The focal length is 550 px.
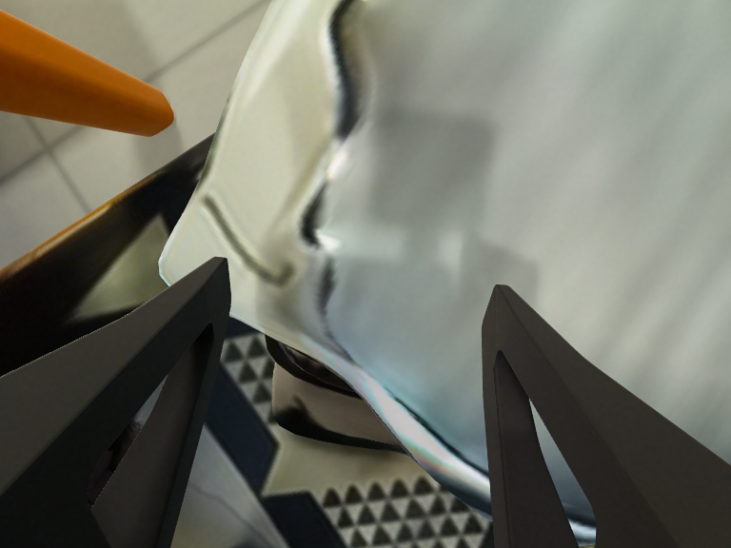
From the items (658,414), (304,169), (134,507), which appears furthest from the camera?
(304,169)

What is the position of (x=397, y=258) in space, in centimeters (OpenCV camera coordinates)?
(1.3, -0.6, 21.7)

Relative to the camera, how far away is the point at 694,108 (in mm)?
240

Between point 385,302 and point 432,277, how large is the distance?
0.85 inches

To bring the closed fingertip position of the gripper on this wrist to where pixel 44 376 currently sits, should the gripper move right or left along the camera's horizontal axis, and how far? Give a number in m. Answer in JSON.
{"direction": "left", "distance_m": 0.039}

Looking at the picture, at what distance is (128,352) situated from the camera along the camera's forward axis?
0.077 metres

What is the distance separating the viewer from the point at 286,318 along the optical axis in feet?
0.730

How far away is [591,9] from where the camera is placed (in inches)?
8.90

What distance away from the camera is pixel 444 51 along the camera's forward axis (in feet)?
0.709

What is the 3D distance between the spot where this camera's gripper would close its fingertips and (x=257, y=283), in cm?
10.1

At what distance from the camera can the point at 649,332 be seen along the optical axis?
238 mm

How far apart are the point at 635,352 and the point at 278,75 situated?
189 mm

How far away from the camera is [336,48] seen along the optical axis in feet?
0.697

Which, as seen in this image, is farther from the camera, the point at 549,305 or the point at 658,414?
the point at 549,305

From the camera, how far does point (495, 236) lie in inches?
8.82

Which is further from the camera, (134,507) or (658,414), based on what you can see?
(134,507)

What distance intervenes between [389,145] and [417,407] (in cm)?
11.1

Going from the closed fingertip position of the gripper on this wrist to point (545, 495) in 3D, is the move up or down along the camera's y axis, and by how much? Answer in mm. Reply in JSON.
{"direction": "down", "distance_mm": 38}

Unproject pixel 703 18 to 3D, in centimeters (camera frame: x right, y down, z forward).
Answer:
(14.6, -11.1, 23.6)

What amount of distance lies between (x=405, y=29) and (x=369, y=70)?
2.2cm

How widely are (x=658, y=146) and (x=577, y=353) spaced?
187 mm

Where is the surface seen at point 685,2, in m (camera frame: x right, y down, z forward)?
(0.137, -0.116, 0.234)

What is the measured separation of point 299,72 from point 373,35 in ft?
0.106

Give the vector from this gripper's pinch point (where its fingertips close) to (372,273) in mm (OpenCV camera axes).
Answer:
(4, -4, 92)

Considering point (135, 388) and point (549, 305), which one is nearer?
point (135, 388)

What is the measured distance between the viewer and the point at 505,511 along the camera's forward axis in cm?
10.2

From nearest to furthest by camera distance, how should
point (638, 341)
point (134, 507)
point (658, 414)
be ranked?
point (658, 414)
point (134, 507)
point (638, 341)
